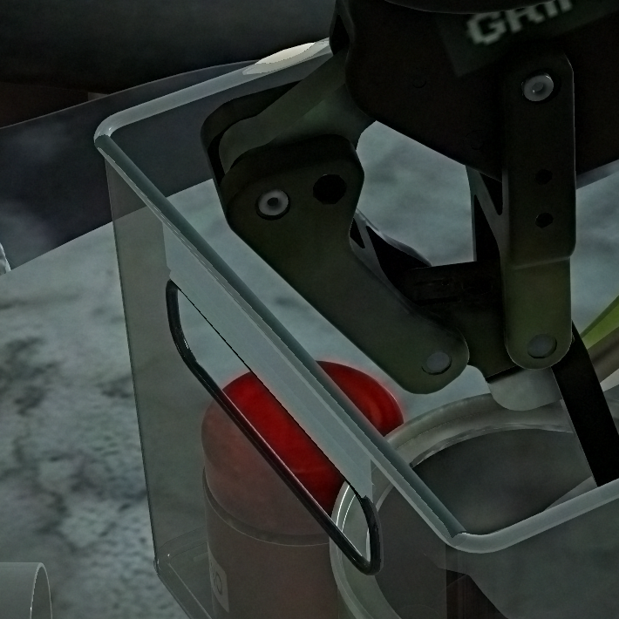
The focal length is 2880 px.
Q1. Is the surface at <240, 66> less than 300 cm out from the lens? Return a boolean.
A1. True

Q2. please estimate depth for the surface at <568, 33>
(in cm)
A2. 47.4

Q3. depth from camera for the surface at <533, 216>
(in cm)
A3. 48.7

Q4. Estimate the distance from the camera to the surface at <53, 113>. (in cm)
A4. 131.3

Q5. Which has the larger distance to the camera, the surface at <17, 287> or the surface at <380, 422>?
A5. surface at <17, 287>

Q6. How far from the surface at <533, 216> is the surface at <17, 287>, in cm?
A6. 29.6

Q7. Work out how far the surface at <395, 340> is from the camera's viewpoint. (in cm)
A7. 50.1

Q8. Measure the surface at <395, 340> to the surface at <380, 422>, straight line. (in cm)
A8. 12.4

